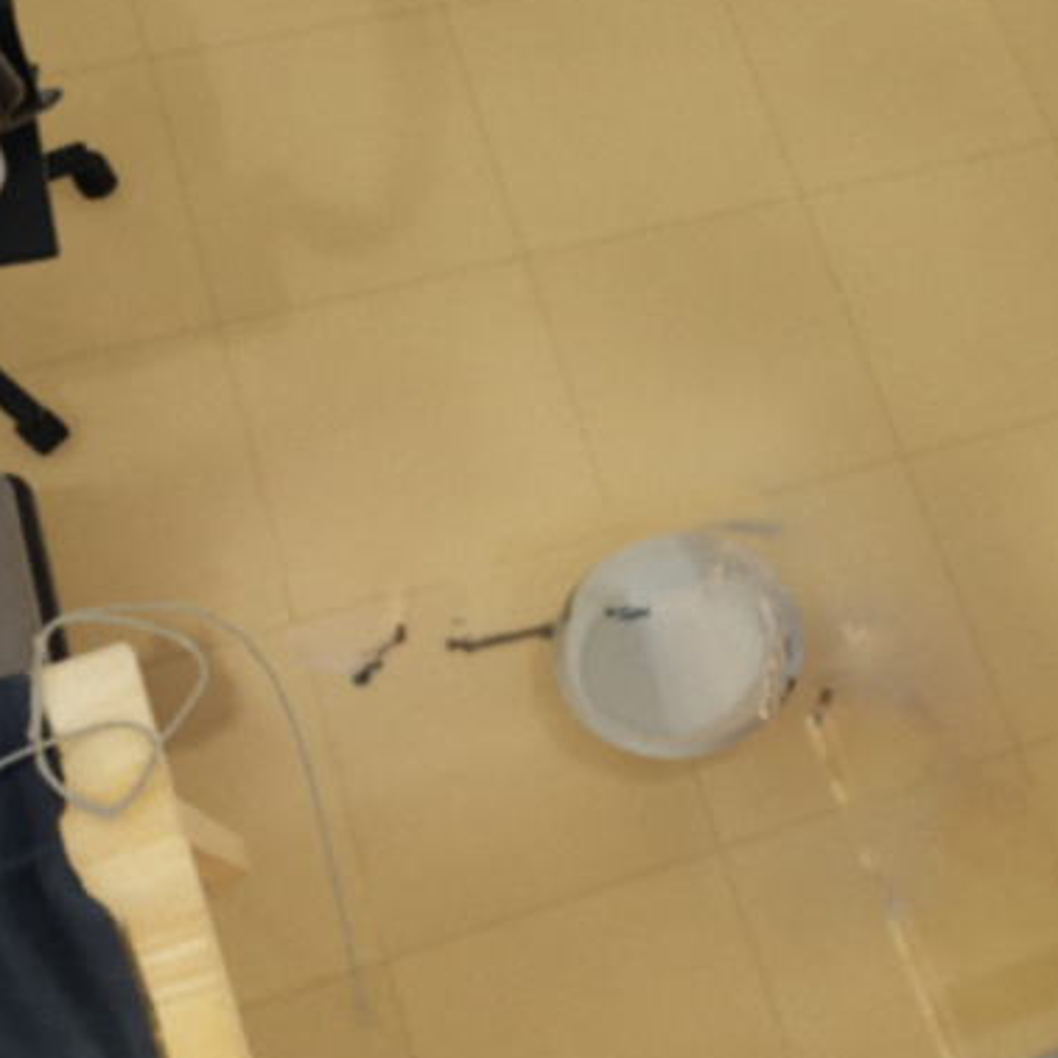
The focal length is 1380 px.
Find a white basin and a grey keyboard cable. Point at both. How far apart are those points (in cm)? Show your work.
White basin: at (647, 617), depth ~ 169.8 cm
Grey keyboard cable: at (85, 804), depth ~ 83.7 cm
Difference in the image plane ~ 34.5 cm
Depth difference = 169.8 - 83.7 = 86.1 cm
Distance = sqrt(difference in the image plane**2 + depth difference**2) = sqrt(34.5**2 + 86.1**2) = 92.8 cm
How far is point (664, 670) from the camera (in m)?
1.68
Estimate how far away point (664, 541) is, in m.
1.64
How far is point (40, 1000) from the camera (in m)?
0.81
